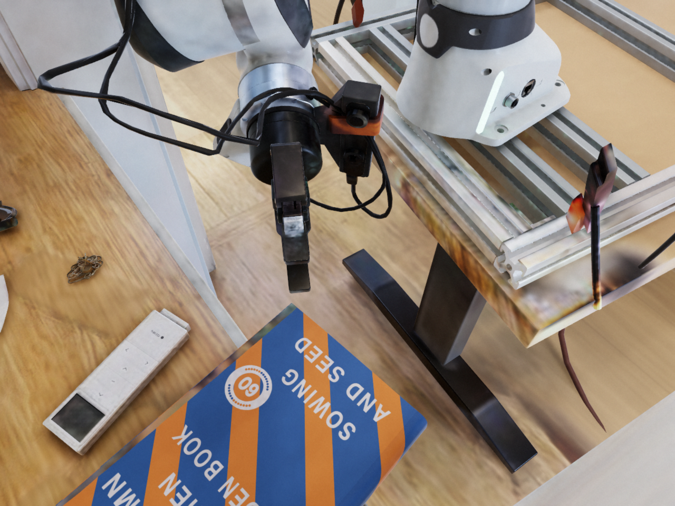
Input: Would the white remote control @ (79,426) be farther from the viewpoint than the spot at (324,114)? Reply YES or NO.
Output: NO
Input: distance from camera to the spot at (227,120)? Report lengths in cm.
Output: Its depth is about 55.5cm.
Input: Distance of the spot at (330,351) from the lens? Report lengths in cm.
Output: 43.5cm or so.
Input: Depth of the spot at (490,153) from the viewer? Report lengths in cm.
Output: Somewhere near 61.8cm.
Input: What distance is the spot at (68,328) from the camera at? Report lengths in cm.
Output: 48.0cm, roughly.
